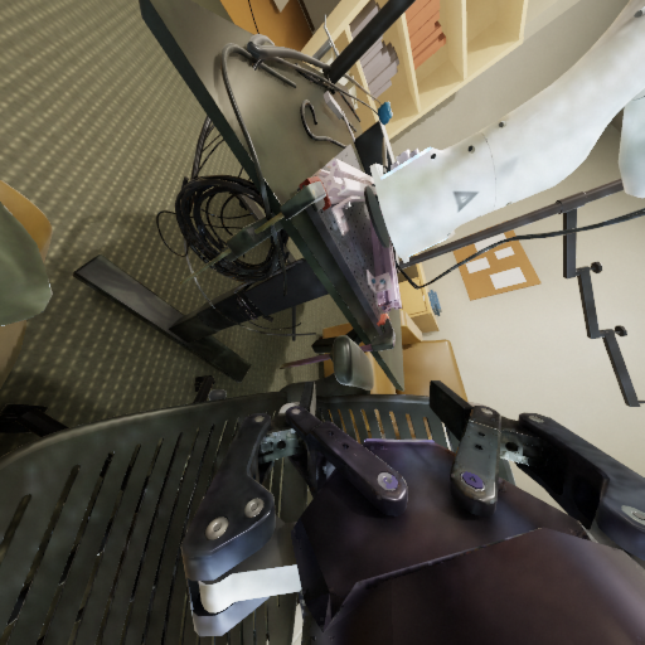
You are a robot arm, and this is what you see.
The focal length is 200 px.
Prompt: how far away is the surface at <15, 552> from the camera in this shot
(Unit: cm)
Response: 18.6

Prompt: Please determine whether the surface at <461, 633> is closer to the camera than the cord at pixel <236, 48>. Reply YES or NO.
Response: YES

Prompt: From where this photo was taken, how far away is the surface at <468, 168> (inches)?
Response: 10.3

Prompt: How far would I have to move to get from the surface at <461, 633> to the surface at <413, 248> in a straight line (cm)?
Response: 40.2

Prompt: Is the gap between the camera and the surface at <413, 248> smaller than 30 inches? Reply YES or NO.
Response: YES

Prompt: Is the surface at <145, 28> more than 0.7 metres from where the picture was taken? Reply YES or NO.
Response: YES

